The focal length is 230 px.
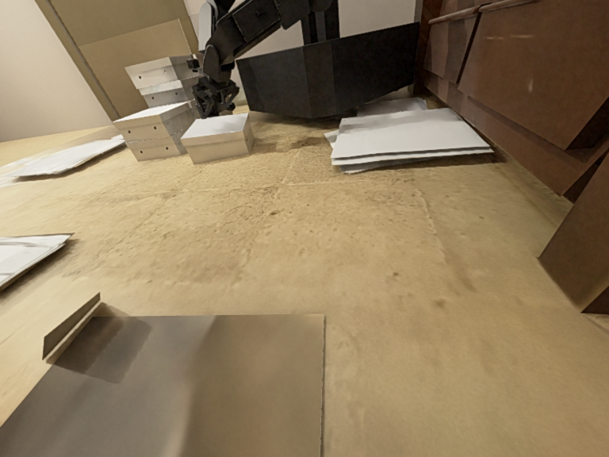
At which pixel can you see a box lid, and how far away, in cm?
[221, 130], 75.2 cm

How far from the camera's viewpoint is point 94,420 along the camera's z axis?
0.23 metres

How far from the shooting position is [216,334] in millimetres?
276

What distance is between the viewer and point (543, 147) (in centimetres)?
32.3

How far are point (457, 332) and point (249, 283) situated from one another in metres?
0.26

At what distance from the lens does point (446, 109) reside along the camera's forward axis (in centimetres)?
71.2

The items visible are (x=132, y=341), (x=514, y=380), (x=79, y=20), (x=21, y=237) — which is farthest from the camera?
(x=79, y=20)

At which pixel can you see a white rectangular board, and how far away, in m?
(435, 131), 0.576 m

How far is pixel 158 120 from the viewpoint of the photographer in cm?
81.0

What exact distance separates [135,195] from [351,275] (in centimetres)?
66.9

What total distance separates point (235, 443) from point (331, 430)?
8.1cm

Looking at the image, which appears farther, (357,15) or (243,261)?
(357,15)

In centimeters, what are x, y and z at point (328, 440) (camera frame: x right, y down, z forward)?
(2.0, 17.4, 18.9)

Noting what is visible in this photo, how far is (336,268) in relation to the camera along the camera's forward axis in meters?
0.33

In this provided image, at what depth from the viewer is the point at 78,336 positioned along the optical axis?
0.31m

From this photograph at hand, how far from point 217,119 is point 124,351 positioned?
801 mm

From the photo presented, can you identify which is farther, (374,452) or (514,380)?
(514,380)

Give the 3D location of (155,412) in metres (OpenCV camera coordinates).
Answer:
(-0.145, 0.178, 0.223)

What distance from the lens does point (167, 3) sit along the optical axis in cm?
133.6
